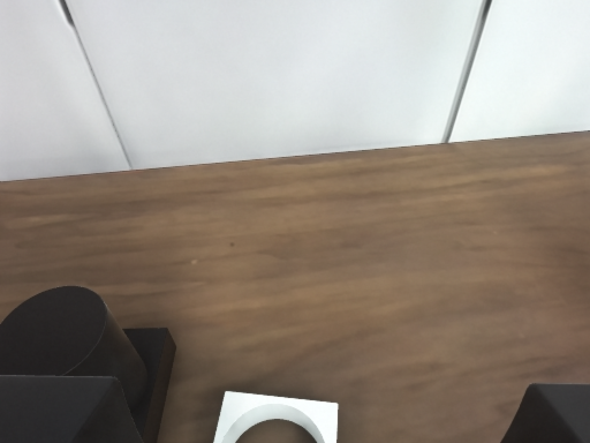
depth at the spot at <326, 157> = 47 centimetres
which farther the spot at <212, 59> vs the spot at <375, 331> = the spot at <212, 59>
depth at the spot at <130, 24> = 39 centimetres
estimated depth of the spot at <461, 133> = 48 centimetres
the spot at <221, 320> distance from lens = 32 centimetres
range to the spot at <479, 359> = 30 centimetres
